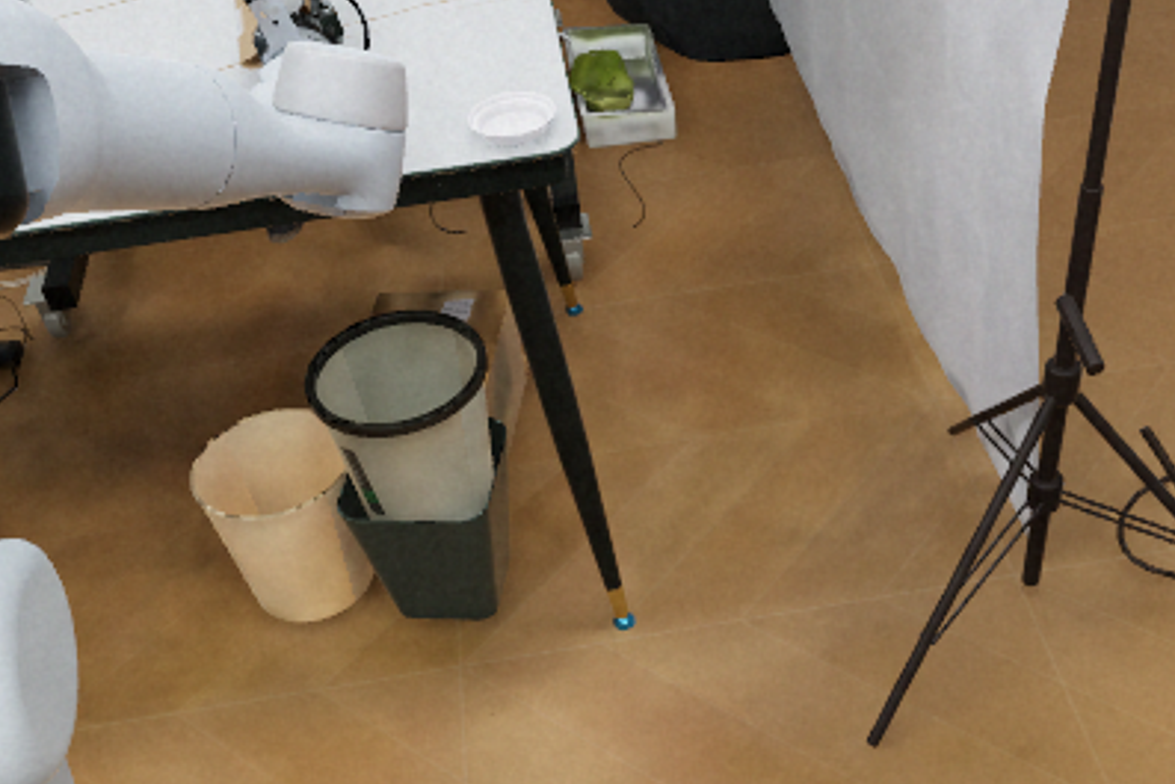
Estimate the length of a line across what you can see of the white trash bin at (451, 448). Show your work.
True size ≈ 18.2 cm
Opposite edges: (354, 485), (490, 446)
Size in the image = √((490 − 354)² + (485 − 446)²) = 141 px
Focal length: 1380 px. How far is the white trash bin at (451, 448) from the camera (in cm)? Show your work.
Distance = focal length × true size ÷ size in the image = 1380 × 18.2 ÷ 141 = 178.1 cm
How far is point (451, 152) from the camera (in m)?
1.423
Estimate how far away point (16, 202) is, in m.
0.671
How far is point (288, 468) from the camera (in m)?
2.029
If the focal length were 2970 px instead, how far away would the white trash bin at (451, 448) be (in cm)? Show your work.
Distance = focal length × true size ÷ size in the image = 2970 × 18.2 ÷ 141 = 383.4 cm
